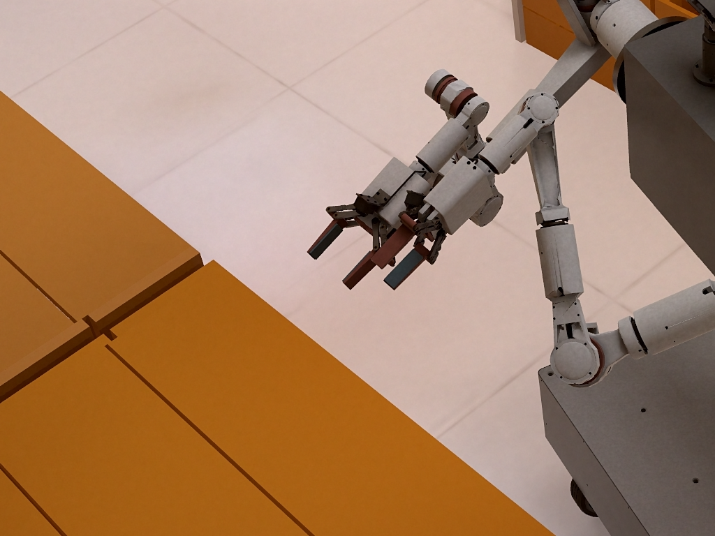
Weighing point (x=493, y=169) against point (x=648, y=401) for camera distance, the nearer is point (x=493, y=169).
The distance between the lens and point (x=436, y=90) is eight feet.
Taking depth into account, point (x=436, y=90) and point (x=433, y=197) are one foot apart.
